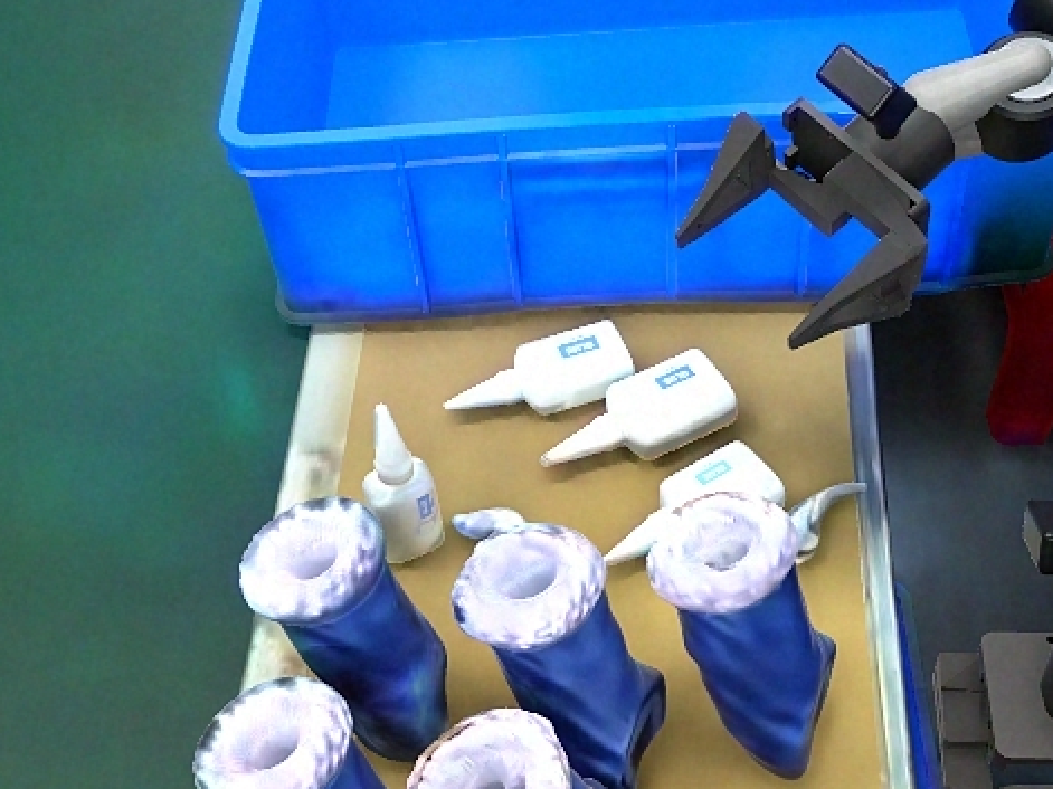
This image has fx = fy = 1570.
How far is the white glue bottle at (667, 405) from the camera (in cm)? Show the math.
True size ≈ 8.0 cm
Edge pixels: (621, 426), (724, 380)
Size in pixels = √((724 − 621)² + (426 − 380)²) = 113 px
Depth = focal length × true size / size in pixels = 1570 × 8.0 / 113 = 111.2 cm
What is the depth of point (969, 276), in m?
1.17
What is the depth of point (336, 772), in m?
0.81
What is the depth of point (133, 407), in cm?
119.3
